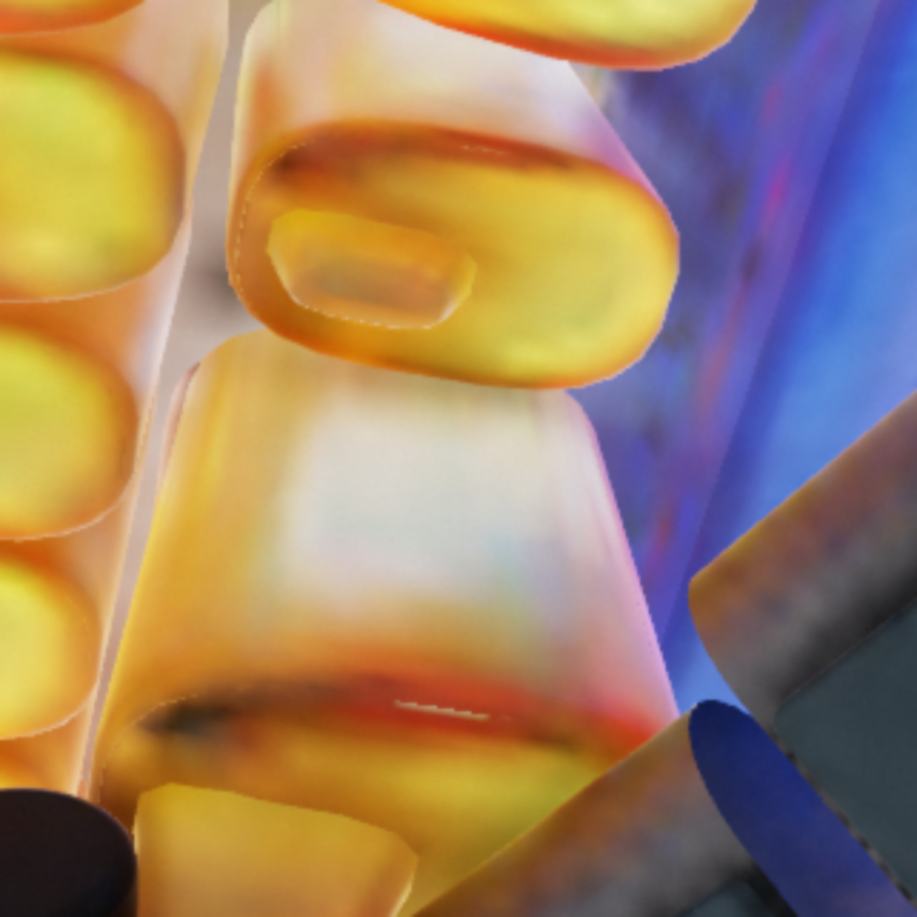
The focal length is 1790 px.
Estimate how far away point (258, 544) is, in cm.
13.2
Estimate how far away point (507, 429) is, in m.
0.16
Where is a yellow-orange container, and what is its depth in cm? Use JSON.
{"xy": [424, 252], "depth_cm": 15.4}
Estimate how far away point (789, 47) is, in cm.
16.6
